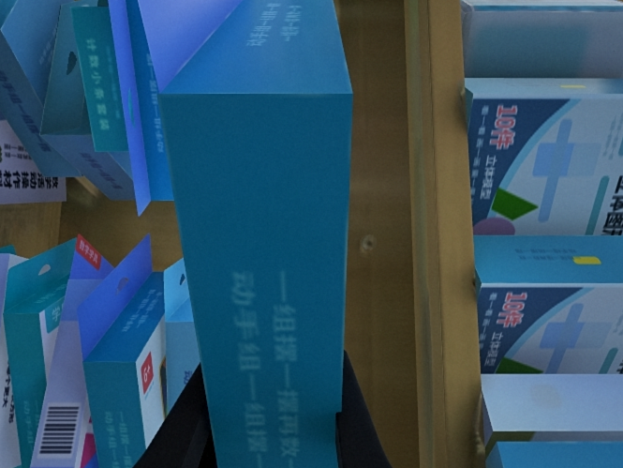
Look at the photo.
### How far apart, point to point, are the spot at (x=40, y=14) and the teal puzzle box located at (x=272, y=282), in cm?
About 27.8 cm.

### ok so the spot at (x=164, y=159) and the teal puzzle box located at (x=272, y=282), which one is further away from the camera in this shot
The spot at (x=164, y=159).

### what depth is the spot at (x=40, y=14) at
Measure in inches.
About 11.2 in.

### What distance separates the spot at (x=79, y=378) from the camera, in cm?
About 27.3 cm.

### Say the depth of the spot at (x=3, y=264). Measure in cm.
About 28.2 cm.

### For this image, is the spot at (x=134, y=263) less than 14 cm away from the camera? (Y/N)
N.

